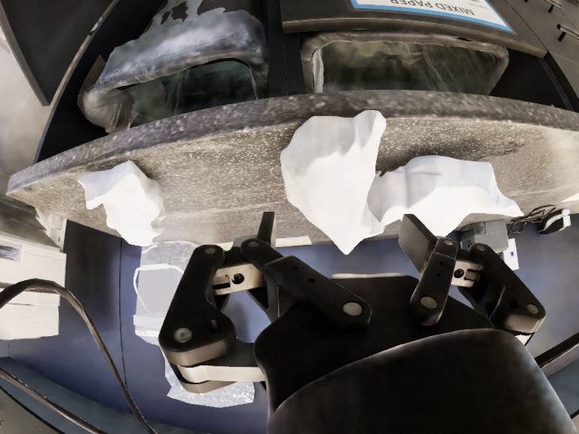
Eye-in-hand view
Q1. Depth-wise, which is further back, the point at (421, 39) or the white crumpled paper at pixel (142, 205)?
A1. the point at (421, 39)

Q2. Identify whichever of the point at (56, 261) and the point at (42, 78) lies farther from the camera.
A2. the point at (56, 261)

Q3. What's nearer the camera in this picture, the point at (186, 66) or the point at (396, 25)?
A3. the point at (396, 25)

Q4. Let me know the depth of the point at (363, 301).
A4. 7.6 cm

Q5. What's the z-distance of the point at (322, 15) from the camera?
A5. 27.1 cm

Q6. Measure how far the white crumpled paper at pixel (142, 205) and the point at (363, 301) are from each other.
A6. 25.7 cm

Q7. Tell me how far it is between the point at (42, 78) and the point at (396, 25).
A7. 57.1 cm

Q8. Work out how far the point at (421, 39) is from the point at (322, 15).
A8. 15.9 cm

